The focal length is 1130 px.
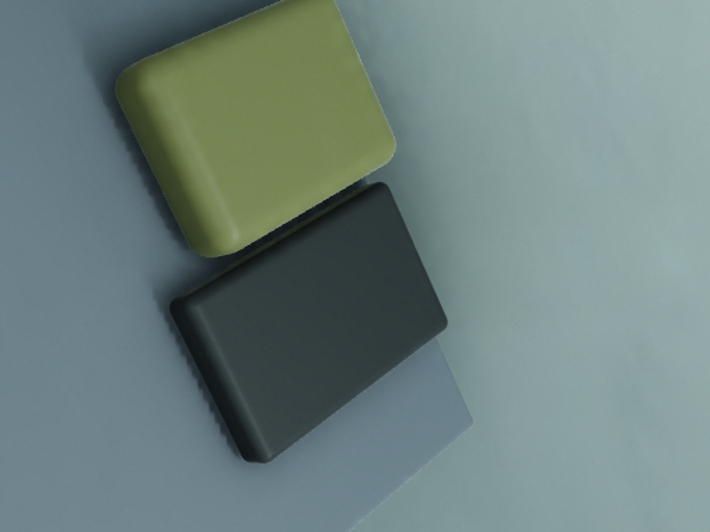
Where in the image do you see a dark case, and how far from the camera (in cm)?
(308, 293), 74.0 cm

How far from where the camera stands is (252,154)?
2.297ft

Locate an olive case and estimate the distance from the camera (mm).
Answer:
[230,108], 694 mm

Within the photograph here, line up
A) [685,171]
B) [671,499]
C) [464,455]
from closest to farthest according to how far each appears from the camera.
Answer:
[685,171] → [671,499] → [464,455]

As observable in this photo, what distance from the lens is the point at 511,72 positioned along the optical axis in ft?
2.694

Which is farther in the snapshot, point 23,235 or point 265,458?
point 265,458

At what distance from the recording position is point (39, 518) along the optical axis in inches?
25.34

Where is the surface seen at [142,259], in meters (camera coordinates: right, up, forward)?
(-0.133, 0.004, 0.701)

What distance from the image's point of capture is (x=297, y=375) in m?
0.728

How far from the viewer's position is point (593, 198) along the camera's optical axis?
82.2 centimetres

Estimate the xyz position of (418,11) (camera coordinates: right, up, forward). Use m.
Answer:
(0.048, 0.194, 0.858)

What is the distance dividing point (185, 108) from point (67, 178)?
82 millimetres

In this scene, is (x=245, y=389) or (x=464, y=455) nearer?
(x=245, y=389)

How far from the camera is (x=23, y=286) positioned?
65.2cm

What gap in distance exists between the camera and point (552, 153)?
2.720 ft

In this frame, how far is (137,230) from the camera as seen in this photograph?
701 mm

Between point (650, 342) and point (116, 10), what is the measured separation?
45.3 centimetres

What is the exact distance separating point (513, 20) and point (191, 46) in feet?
0.799

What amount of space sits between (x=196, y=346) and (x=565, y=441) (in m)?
0.398
